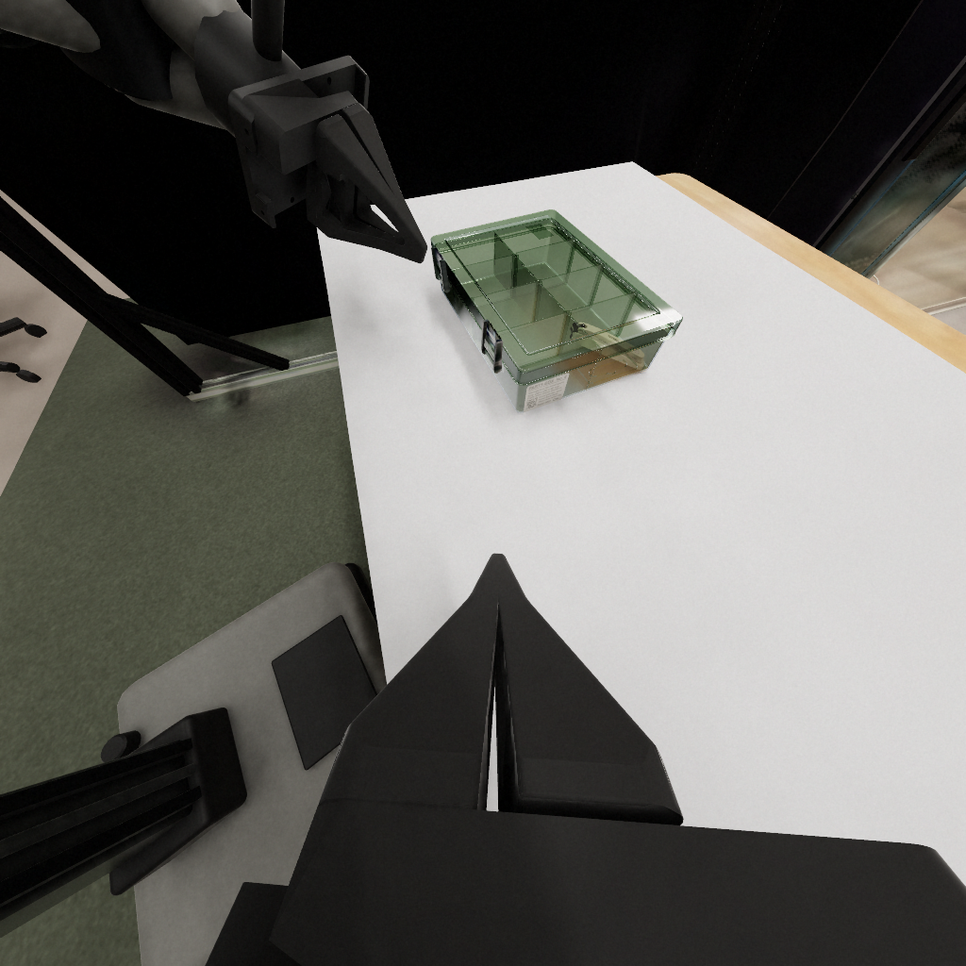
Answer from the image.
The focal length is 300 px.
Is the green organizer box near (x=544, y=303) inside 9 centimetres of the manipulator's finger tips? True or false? false
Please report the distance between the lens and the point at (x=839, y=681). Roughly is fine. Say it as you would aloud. fifteen centimetres
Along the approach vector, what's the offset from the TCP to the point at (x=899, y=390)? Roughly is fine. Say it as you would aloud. eighteen centimetres
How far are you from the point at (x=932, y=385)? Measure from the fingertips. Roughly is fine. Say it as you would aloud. forty centimetres
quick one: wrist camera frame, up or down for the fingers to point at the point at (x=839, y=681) down
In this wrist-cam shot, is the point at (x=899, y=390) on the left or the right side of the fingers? right
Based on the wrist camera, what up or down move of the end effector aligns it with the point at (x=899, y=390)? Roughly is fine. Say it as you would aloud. up three centimetres
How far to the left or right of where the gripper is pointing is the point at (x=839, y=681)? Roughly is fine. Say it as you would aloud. right eighteen centimetres
